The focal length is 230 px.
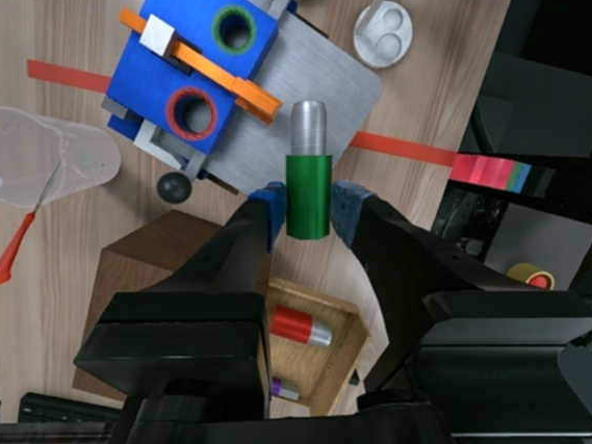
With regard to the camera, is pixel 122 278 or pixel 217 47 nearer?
pixel 217 47

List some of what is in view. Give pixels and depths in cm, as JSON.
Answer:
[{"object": "green cylinder", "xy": [301, 209], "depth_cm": 10.8}, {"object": "clear measuring cup", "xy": [18, 154], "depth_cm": 22.5}, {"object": "red cylinder", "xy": [284, 322], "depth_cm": 24.7}, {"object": "white disc", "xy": [372, 27], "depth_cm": 23.8}, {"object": "orange bar", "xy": [245, 89], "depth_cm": 11.6}]

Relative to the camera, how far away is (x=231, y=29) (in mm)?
136

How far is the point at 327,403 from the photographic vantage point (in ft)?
0.89

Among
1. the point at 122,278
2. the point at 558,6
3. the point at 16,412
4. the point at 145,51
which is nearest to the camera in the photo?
the point at 145,51

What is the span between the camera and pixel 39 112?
25.7 cm

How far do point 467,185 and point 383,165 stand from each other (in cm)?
15.8

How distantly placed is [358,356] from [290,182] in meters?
0.20

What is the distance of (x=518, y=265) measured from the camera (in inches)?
20.33

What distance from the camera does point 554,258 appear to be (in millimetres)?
521

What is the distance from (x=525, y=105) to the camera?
49.4 centimetres

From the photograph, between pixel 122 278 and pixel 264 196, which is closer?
pixel 264 196

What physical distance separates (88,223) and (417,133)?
452 millimetres

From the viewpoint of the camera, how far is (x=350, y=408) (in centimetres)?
43.5

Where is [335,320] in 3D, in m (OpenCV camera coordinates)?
(0.042, 0.105, 0.281)

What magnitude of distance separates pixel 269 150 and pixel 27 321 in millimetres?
478

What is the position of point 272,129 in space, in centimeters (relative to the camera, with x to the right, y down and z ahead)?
(-1.8, -6.9, 15.8)

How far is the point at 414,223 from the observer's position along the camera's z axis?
329mm
